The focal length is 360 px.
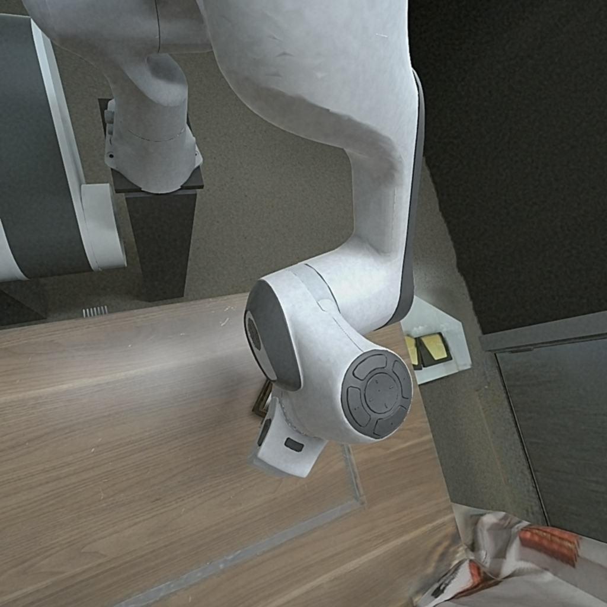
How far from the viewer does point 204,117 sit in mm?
1802

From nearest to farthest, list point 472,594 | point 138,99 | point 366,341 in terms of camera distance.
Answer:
point 366,341 < point 138,99 < point 472,594

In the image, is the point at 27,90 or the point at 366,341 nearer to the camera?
the point at 366,341

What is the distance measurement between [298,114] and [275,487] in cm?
66.0

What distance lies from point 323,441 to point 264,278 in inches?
7.78

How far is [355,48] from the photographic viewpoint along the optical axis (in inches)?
6.93

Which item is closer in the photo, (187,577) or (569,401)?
(187,577)

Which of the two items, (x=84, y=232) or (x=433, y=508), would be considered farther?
(x=84, y=232)

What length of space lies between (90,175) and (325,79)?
1.708 metres

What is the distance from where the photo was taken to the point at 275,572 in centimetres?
64.4

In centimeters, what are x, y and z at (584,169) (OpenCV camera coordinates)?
(114.2, -54.3, 146.5)

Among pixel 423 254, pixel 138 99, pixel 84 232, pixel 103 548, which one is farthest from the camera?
pixel 423 254

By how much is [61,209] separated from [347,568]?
958 millimetres

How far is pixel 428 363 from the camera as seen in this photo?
1502 mm

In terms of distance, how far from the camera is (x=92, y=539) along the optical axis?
0.569 m

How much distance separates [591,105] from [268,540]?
6.012 ft

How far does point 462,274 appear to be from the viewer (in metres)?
2.103

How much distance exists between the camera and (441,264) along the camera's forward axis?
209.8cm

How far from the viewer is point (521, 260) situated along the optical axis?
1773 millimetres

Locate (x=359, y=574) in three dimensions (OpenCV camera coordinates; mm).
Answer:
(107, 519, 692)

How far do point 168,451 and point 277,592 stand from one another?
31.5 centimetres

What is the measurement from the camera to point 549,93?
5.047ft

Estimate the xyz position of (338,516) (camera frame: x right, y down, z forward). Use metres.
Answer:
(0.069, 0.416, 0.705)
